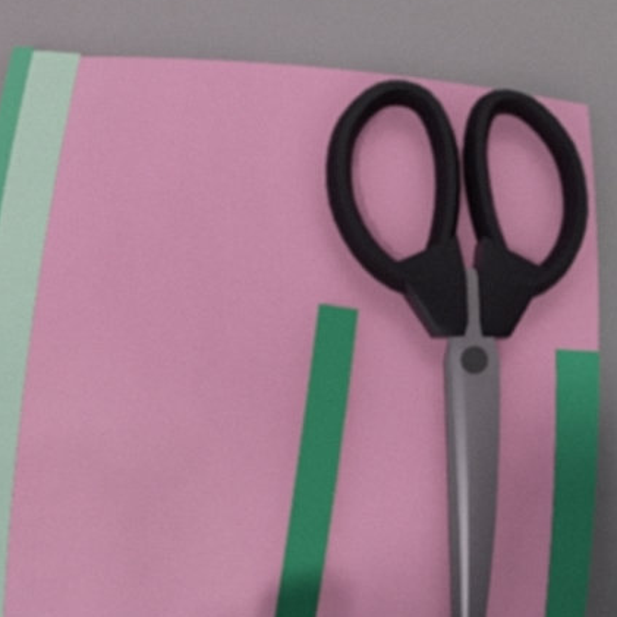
Can you measure the point at (529, 455) to the black handled scissors located at (465, 317)? I need it in m. Reply in plain English. -> Roughly 0.035 m.
Report the depth value at the black handled scissors located at (465, 317). I need it in m. Reply in plain English. -> It's 0.149 m away.
Please tell me the depth of the point at (69, 98) as seen from the camera. I need it in m. Reply in plain English. -> Around 0.161 m.
How far does the camera sit from the point at (529, 455)? I need it in m. Reply in plain English. -> It's 0.152 m away.
Not the pixel distance, the real one: how far is the point at (69, 98) from the point at (236, 528)? I need it in m. Reply in plain English. -> About 0.107 m, straight-line.
distance camera the point at (482, 452)
I need it in m. Reply in plain English. -> It's about 0.146 m away.
What's the depth of the point at (488, 542) in this frame? I need it in m. Reply in plain English. -> That's 0.142 m.
